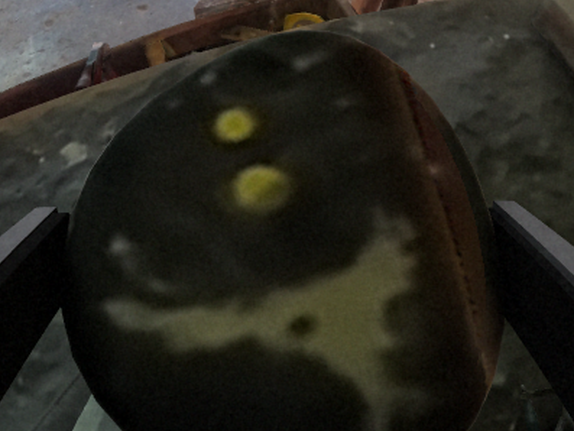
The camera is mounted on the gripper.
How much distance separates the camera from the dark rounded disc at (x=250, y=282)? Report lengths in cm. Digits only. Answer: 7.2
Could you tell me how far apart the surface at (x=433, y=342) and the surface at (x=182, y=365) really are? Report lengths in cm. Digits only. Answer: 3.5
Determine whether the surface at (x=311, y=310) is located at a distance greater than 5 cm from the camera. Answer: yep
